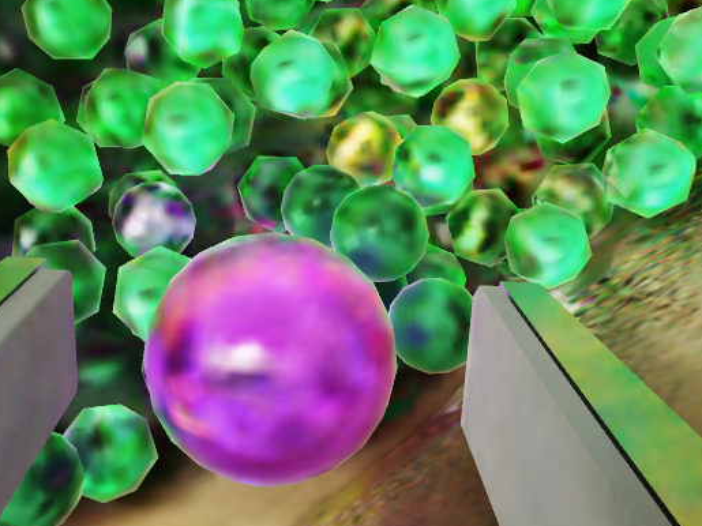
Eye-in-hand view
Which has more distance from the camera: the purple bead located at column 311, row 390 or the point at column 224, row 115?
the point at column 224, row 115

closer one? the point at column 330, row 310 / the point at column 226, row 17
the point at column 330, row 310

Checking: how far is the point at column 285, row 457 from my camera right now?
0.074 meters

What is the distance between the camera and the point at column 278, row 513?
0.116 meters

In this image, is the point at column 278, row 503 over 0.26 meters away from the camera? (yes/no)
no

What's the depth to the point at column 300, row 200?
0.110 meters

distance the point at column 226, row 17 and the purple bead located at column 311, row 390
0.068 meters

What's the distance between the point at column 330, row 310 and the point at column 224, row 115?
0.041 meters

